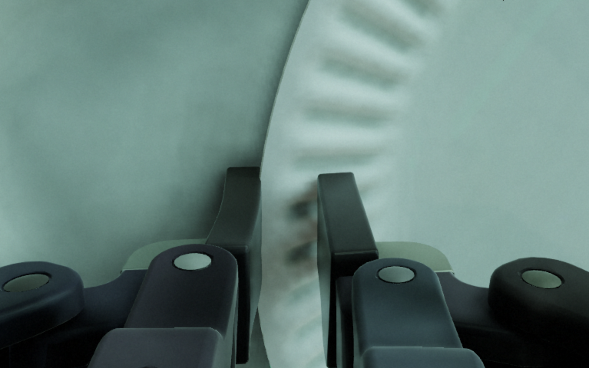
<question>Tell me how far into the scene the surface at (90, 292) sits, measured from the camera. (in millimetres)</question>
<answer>Approximately 91 millimetres.</answer>
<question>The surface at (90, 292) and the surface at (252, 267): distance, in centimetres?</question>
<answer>About 2.6 centimetres apart.</answer>
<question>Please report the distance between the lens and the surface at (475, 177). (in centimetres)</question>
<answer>The depth is 16.0 centimetres.</answer>
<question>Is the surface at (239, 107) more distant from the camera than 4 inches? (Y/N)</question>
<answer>Y</answer>
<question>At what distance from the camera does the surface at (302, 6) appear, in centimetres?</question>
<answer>About 12.9 centimetres.</answer>
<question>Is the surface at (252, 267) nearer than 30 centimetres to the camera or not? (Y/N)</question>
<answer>Y</answer>
